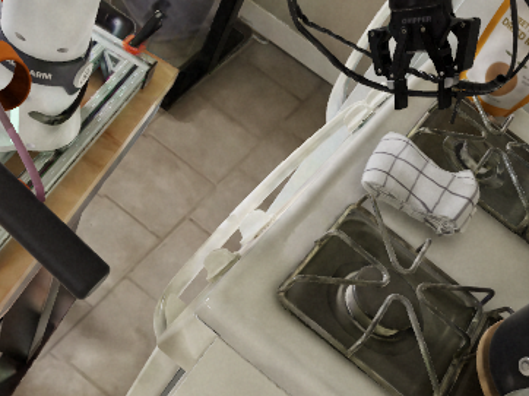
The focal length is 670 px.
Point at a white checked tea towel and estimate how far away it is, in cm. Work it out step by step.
Location: (389, 170)
Edge pixels: (369, 157), (473, 213)
Apparent size = sqrt((473 - 369)**2 + (213 - 157)**2) = 118 px
True size ~ 15.4 cm
Depth = focal length * true size / apparent size = 670 * 15.4 / 118 = 87.4 cm
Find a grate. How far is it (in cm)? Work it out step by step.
Location: (316, 247)
Edge pixels: (315, 240), (460, 357)
Apparent size = sqrt((460 - 315)**2 + (357 - 240)**2) = 186 px
True size ~ 22.0 cm
Depth = focal length * true size / apparent size = 670 * 22.0 / 186 = 79.2 cm
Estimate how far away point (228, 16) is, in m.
2.15
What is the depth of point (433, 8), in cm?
78.5
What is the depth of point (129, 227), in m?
1.91
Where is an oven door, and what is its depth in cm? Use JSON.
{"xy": [174, 307], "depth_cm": 85.5}
